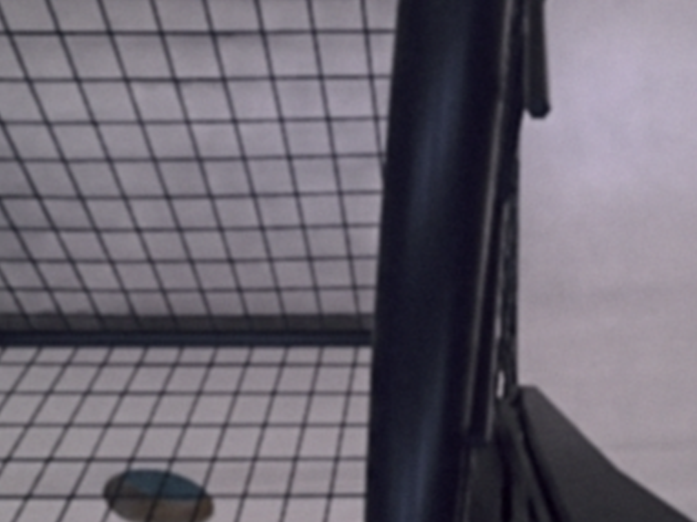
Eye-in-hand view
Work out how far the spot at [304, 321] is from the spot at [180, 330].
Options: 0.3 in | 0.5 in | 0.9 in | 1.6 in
1.6 in
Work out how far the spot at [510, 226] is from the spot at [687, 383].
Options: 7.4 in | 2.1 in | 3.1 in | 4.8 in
7.4 in
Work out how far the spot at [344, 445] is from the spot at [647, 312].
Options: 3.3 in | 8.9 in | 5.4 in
5.4 in
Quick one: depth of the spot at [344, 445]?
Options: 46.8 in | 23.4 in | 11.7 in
11.7 in
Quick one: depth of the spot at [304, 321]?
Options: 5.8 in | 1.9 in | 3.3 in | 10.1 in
10.1 in
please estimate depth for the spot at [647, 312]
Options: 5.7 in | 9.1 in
9.1 in
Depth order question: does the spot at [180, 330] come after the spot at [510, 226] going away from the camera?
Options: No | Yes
Yes
